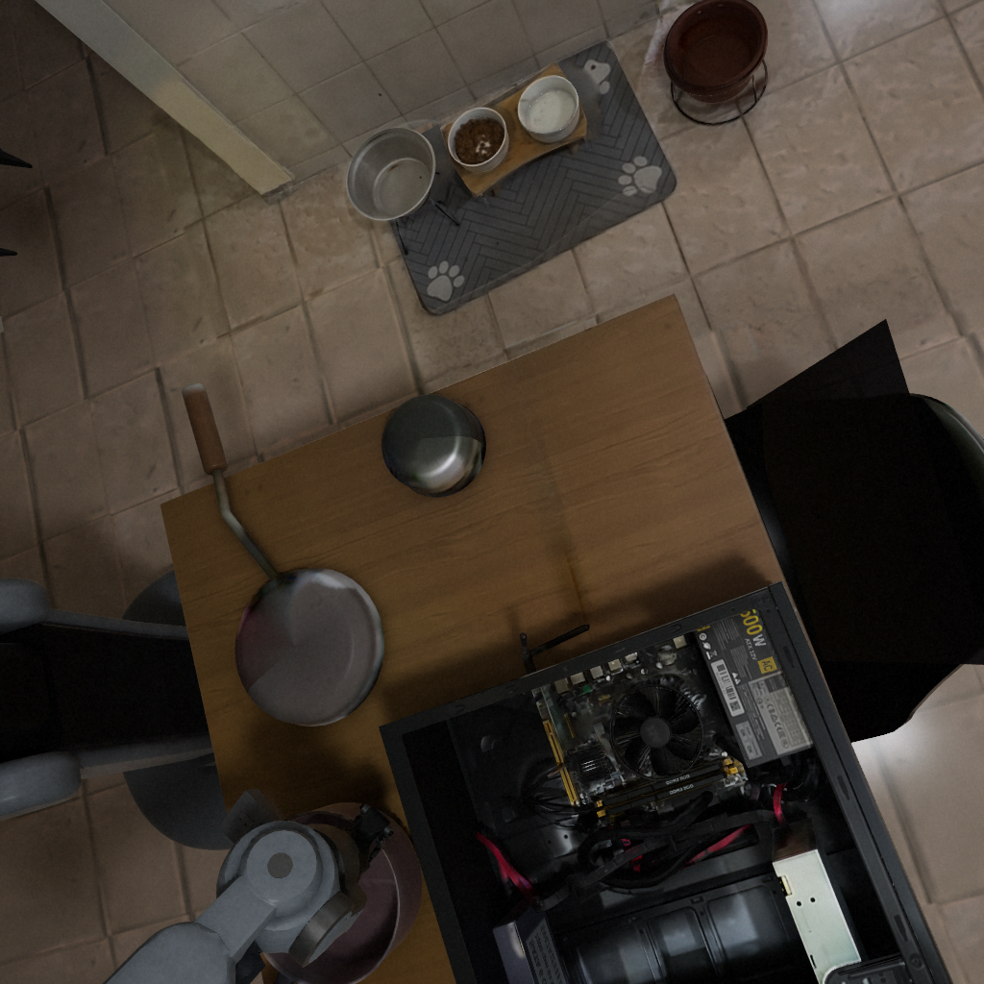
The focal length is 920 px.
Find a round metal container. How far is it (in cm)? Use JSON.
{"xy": [434, 461], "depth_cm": 107.6}
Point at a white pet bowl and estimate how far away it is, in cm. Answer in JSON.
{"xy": [541, 100], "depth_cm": 191.7}
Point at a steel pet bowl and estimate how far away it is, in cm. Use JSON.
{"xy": [402, 154], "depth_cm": 194.0}
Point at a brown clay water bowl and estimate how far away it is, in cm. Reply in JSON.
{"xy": [708, 40], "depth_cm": 180.6}
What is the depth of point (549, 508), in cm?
109.1
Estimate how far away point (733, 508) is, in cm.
102.9
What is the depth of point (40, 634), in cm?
112.7
